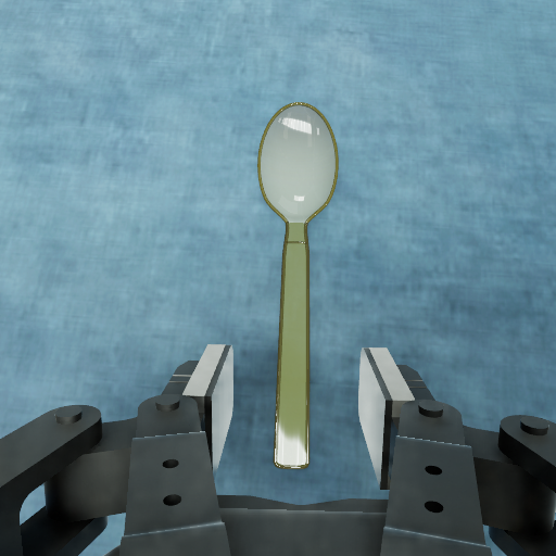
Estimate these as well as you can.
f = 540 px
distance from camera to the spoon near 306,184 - 21.3cm
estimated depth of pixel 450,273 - 20.1cm
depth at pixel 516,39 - 23.6cm
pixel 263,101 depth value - 22.6cm
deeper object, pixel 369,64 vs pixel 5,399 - Pixel 369,64
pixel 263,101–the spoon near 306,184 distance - 4.3cm
